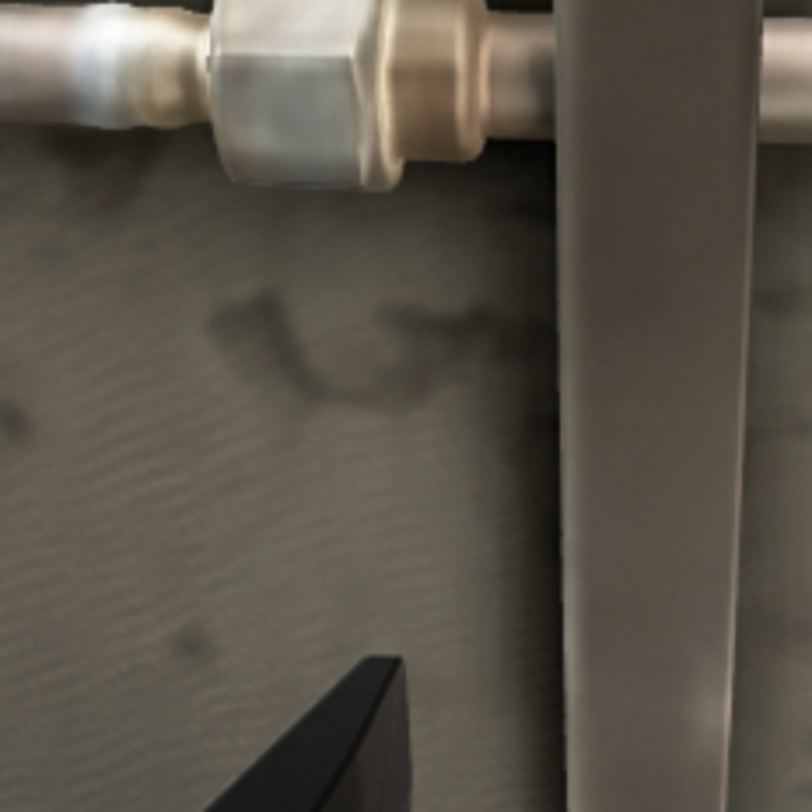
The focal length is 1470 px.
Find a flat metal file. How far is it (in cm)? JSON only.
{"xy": [635, 572], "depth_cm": 16.8}
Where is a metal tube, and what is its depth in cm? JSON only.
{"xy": [337, 103], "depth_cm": 14.4}
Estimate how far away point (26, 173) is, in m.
0.174
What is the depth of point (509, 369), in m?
0.179
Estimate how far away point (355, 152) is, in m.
0.146
